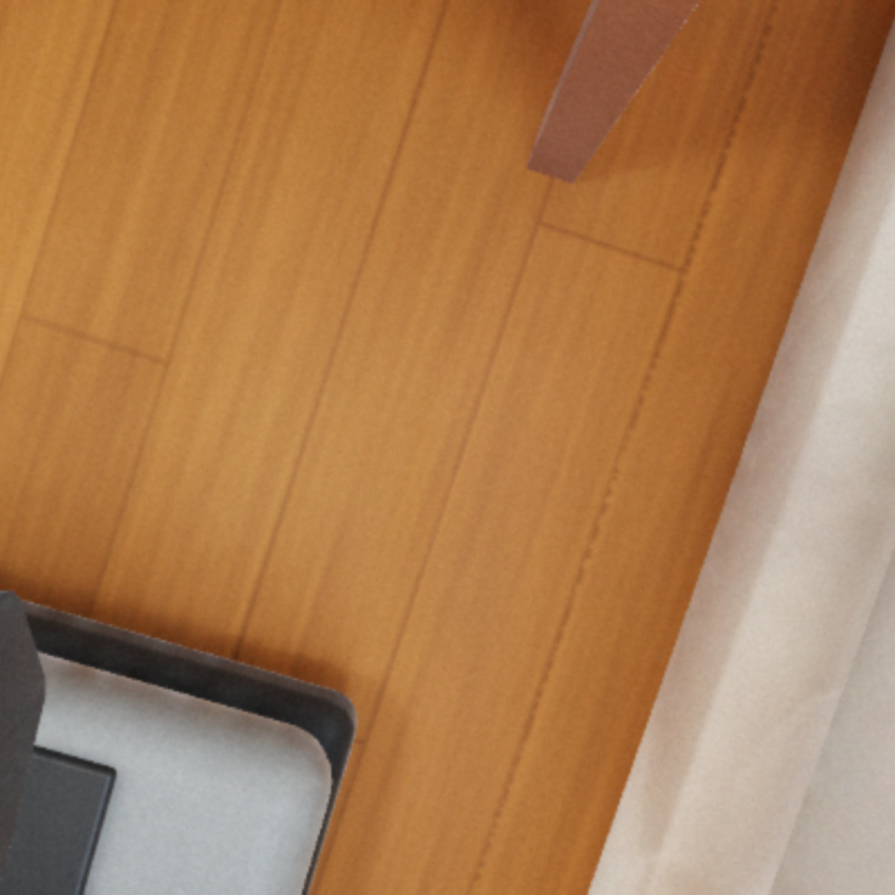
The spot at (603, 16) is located 44.4 cm from the end effector's fingertips.
